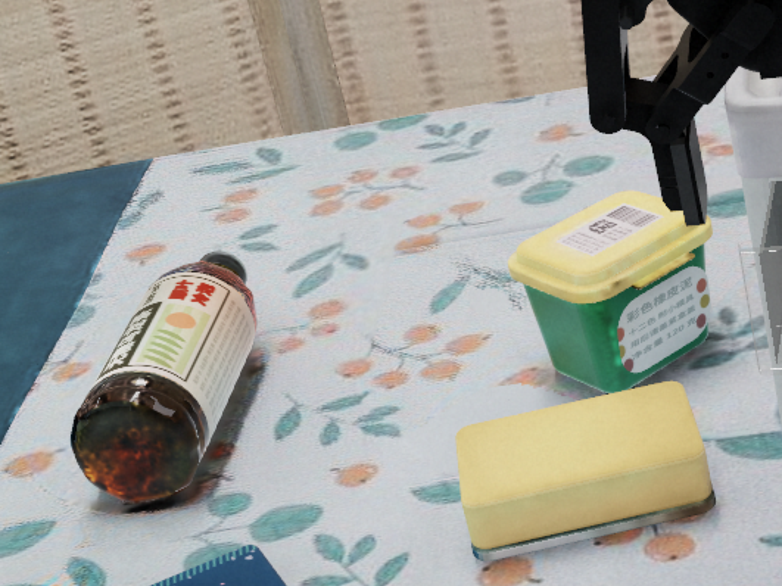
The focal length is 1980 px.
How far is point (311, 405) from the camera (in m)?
1.05
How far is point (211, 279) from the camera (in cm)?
106.7
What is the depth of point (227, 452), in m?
1.02
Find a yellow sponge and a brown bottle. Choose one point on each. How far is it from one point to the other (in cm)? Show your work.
Yellow sponge: pixel (607, 463), depth ≈ 88.2 cm
Brown bottle: pixel (162, 417), depth ≈ 95.8 cm
Difference across the image ≈ 21.4 cm
Depth difference = 95.8 - 88.2 = 7.6 cm
Total distance = √(difference across the image² + depth difference²) = √(21.4² + 7.6²) = 22.7 cm
